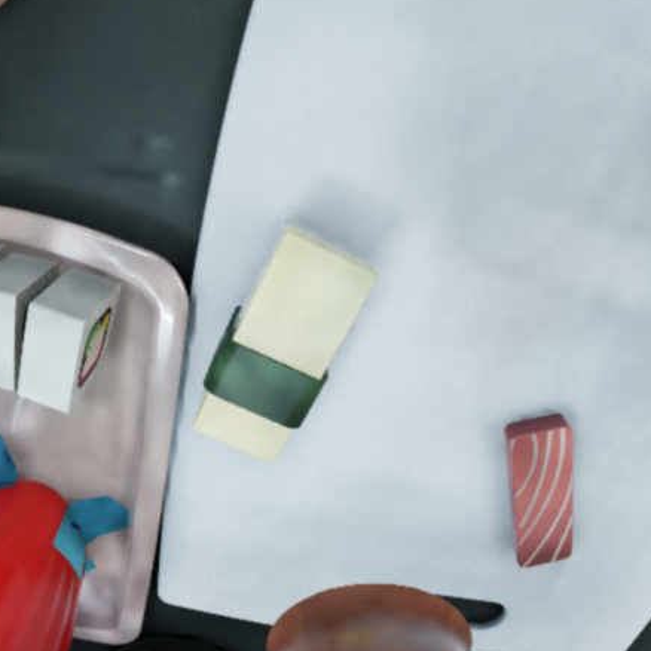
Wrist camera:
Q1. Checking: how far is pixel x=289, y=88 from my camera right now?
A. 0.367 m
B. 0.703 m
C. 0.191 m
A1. C. 0.191 m

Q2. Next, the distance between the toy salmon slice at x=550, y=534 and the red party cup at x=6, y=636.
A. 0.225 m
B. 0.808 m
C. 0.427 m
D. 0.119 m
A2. A. 0.225 m

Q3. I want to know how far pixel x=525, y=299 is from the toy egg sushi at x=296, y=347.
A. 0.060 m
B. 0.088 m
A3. B. 0.088 m

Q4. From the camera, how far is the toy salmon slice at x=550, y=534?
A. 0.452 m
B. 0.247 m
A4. B. 0.247 m

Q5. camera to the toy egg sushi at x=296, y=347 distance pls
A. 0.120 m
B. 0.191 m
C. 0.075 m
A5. B. 0.191 m

